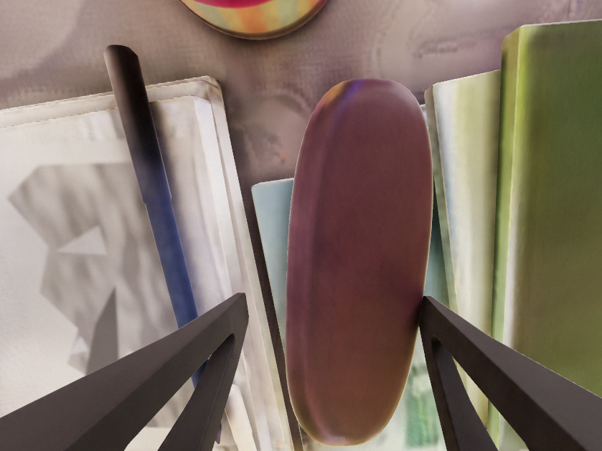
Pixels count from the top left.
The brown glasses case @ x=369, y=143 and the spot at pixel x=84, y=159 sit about 11 cm from each other.
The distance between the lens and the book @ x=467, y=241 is 10 cm.
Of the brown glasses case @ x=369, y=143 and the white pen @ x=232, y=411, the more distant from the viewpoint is the white pen.
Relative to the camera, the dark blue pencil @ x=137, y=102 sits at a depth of 10 cm.
